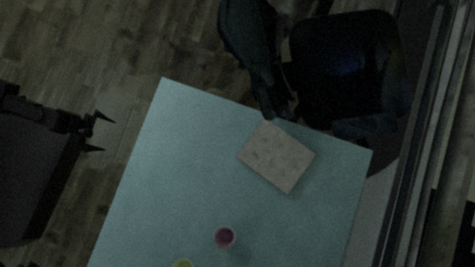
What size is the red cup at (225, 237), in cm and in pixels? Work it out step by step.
Real span ~ 7.4 cm
Opposite edges: (216, 228), (232, 244)
Span in the image = sqrt((232 - 216)**2 + (244 - 228)**2) = 23 px
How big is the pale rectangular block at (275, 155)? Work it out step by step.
Real span ~ 21.9 cm
Opposite edges: (250, 137), (301, 174)
Span in the image = sqrt((301 - 250)**2 + (174 - 137)**2) = 63 px
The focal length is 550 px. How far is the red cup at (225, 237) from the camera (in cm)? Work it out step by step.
Distance = focal length * real span / span in the image = 550 * 7.4 / 23 = 177.0 cm
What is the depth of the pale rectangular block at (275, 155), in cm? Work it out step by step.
Distance = focal length * real span / span in the image = 550 * 21.9 / 63 = 191.2 cm
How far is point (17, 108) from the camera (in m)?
1.83
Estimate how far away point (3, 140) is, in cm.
242.0
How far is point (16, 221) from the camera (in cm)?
234.7
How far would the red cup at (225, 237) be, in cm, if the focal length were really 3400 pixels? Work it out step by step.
Distance = focal length * real span / span in the image = 3400 * 7.4 / 23 = 1093.9 cm
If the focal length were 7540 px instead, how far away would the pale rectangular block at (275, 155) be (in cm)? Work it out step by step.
Distance = focal length * real span / span in the image = 7540 * 21.9 / 63 = 2621.0 cm
